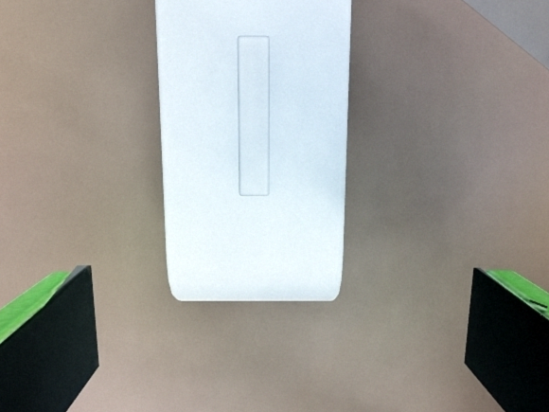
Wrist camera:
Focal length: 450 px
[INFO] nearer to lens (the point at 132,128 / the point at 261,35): the point at 261,35
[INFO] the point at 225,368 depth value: 9 in
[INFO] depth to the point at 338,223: 6 in
